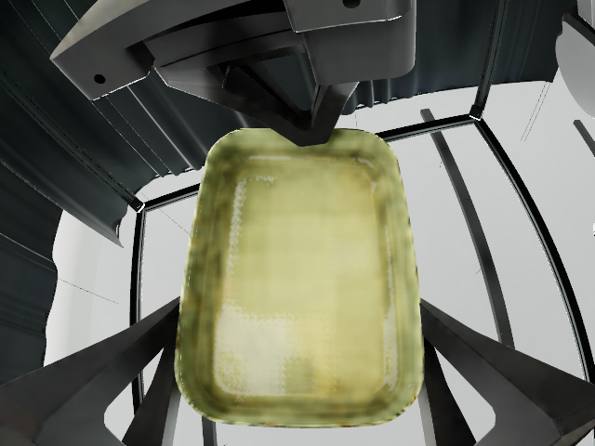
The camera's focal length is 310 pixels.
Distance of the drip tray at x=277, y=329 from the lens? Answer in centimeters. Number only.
11.2
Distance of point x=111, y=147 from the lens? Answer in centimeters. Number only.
153.9
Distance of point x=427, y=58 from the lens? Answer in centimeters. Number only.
147.5
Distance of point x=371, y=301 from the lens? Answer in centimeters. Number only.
11.7
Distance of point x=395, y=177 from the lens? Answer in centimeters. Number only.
12.7
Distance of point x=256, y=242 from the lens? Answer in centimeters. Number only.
12.9
